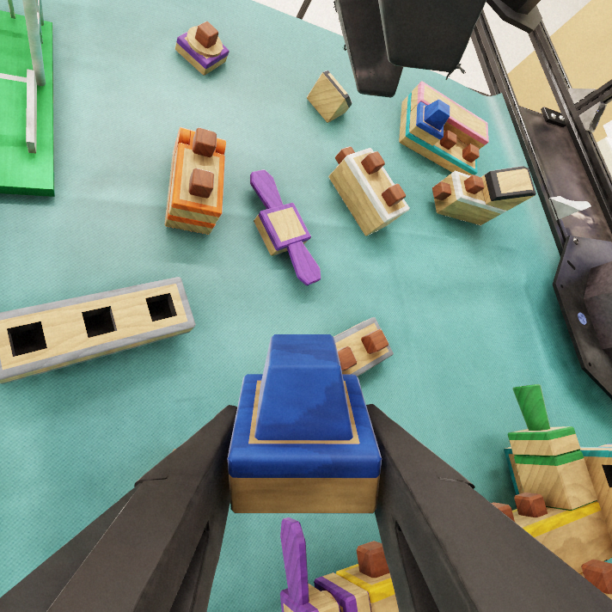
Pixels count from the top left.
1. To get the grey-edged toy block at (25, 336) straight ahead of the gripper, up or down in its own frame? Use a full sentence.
For pointing at the grey-edged toy block at (25, 336), the required vertical shift in the end effector's frame is down.
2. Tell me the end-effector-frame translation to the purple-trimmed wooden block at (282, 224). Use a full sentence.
Using the gripper's own axes, the move from the fingertips to the purple-trimmed wooden block at (282, 224) is 0.008 metres left, 0.017 metres up and 0.203 metres forward.
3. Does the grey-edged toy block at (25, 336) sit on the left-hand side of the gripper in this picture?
yes
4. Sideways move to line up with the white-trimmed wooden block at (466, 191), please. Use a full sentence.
To be in line with the white-trimmed wooden block at (466, 191), the fingertips should slide 0.167 metres right.
